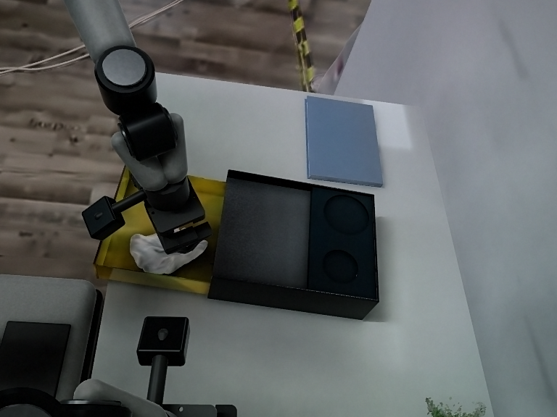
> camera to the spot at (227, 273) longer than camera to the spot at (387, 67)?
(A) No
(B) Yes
(A) No
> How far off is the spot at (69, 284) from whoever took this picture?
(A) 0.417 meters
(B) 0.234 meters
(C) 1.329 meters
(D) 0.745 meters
(C) 1.329 meters
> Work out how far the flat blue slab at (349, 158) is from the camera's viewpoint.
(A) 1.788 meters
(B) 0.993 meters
(B) 0.993 meters
